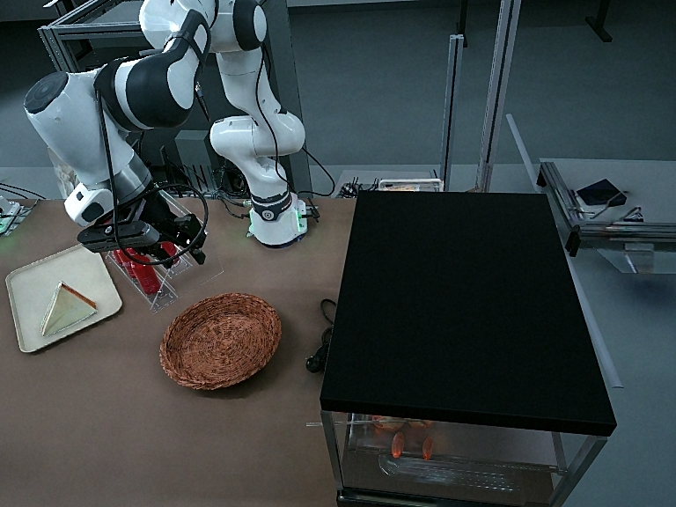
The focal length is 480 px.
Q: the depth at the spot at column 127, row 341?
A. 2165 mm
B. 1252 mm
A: B. 1252 mm
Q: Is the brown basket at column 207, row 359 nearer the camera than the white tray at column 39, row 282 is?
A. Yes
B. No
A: A. Yes
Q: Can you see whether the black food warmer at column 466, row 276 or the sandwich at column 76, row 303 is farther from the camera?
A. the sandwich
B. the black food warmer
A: A. the sandwich
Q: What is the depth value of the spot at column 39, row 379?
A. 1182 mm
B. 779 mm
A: A. 1182 mm
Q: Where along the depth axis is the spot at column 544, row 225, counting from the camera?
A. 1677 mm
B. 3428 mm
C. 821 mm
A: C. 821 mm
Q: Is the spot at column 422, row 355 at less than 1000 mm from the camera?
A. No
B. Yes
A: B. Yes
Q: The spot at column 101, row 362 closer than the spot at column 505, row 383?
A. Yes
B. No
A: B. No
